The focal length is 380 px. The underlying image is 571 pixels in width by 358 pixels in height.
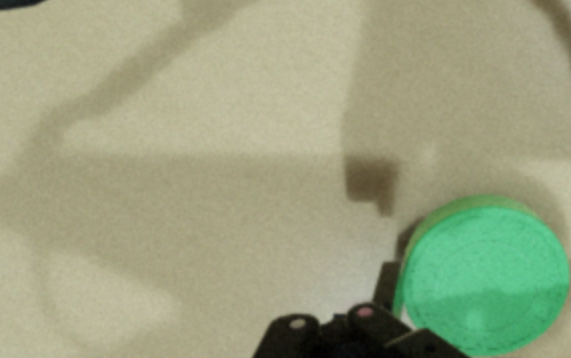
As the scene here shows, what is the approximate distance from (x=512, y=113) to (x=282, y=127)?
0.09 m

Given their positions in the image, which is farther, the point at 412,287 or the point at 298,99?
the point at 298,99

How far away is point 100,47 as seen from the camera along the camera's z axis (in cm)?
18.7

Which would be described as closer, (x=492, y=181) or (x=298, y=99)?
(x=492, y=181)

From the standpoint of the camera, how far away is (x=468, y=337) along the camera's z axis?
0.14 m

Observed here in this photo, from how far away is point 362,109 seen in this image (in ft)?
0.52

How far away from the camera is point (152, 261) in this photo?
0.20 meters

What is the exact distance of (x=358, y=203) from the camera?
0.17 meters

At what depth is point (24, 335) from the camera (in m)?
0.24

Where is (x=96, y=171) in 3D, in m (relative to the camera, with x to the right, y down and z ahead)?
(-0.069, 0.001, 0.200)

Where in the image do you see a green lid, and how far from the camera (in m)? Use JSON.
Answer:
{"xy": [470, 273], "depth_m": 0.135}

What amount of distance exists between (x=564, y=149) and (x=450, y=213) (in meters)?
0.05

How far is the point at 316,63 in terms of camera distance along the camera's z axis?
16.0 cm

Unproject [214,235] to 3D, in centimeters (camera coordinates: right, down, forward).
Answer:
(-2.6, 2.7, 19.0)

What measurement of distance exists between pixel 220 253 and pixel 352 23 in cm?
11.0

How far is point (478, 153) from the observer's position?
14.4 cm

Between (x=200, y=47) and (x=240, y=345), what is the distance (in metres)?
0.13
